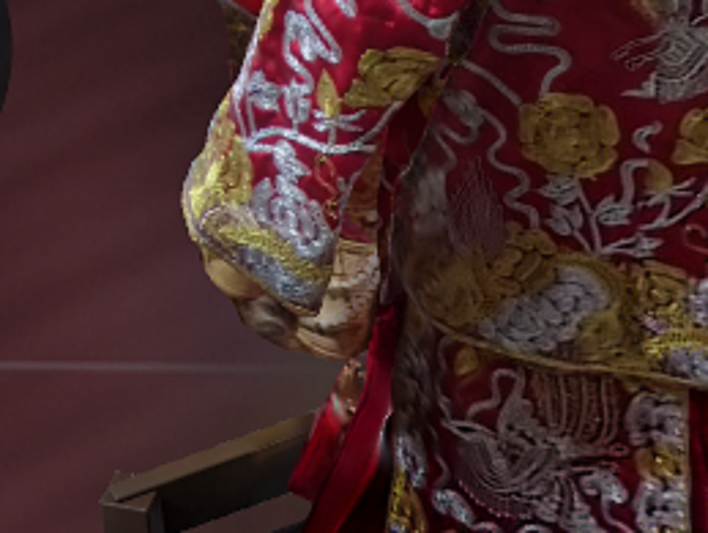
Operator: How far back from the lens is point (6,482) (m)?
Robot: 3.63 m
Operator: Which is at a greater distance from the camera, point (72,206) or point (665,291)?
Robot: Point (72,206)
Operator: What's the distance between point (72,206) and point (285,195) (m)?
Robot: 1.84 m
